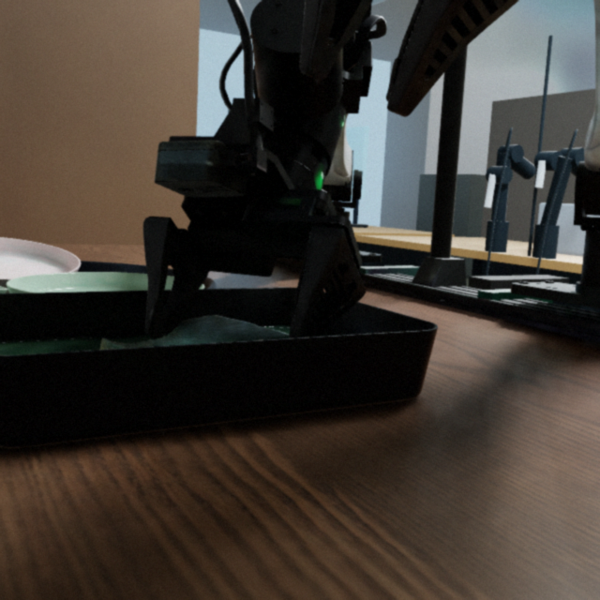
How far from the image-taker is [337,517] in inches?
10.30

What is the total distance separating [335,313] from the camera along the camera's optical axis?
432mm

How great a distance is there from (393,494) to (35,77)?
4.170 ft

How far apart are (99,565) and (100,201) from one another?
127.1 cm

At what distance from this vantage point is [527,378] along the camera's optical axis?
490mm

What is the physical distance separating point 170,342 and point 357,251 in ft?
0.42

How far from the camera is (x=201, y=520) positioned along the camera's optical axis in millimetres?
254

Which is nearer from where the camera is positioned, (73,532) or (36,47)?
(73,532)

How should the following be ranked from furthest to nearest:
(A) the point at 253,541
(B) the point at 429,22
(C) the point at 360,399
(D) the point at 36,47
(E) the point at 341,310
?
(D) the point at 36,47
(E) the point at 341,310
(C) the point at 360,399
(A) the point at 253,541
(B) the point at 429,22

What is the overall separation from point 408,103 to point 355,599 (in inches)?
6.34

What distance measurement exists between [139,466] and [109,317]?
0.705ft

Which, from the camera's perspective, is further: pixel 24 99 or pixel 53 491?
pixel 24 99

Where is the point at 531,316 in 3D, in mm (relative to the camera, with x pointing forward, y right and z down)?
(694, 231, 16)

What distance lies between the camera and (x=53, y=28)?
4.332 feet

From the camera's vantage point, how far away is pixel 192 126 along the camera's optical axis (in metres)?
1.47

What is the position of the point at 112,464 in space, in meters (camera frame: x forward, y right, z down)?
(0.301, -0.082, 0.071)

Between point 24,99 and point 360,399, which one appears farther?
point 24,99

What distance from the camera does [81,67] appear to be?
135.2 cm

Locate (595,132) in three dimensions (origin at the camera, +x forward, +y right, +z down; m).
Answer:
(0.551, 0.235, -0.133)

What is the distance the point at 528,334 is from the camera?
2.166 ft

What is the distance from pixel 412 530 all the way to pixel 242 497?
0.222 feet

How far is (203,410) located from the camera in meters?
0.35

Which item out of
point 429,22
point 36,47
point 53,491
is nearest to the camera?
point 429,22
